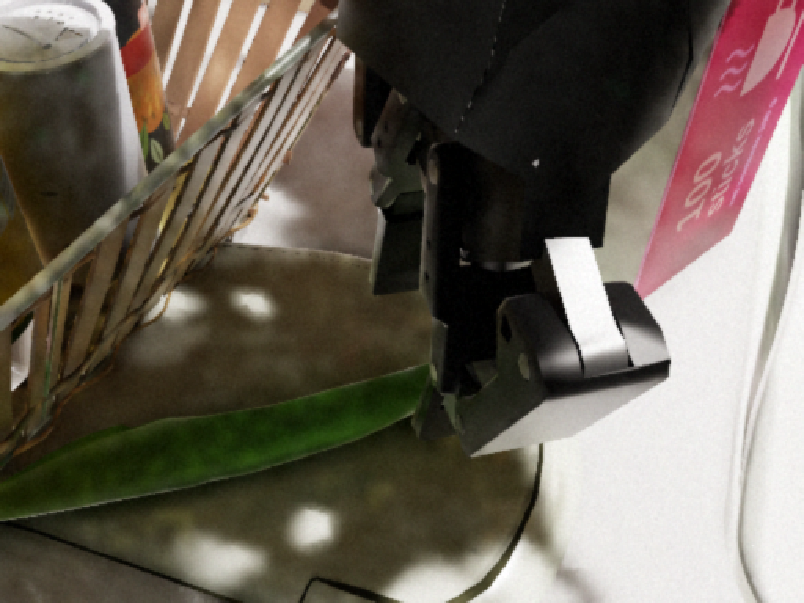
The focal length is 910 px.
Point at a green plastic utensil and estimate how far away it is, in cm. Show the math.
Position in the image: (91, 457)
Edge pixels: (209, 414), (222, 478)
Size in pixels = √((222 − 209)² + (478 − 414)²) = 65 px
Actual size ≈ 2.0 cm
Distance = focal length × actual size / size in pixels = 910 × 2.0 / 65 = 28.0 cm
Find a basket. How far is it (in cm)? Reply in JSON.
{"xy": [220, 195], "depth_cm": 28.6}
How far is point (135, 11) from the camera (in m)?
0.289
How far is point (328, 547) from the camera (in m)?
0.262
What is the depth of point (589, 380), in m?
0.167
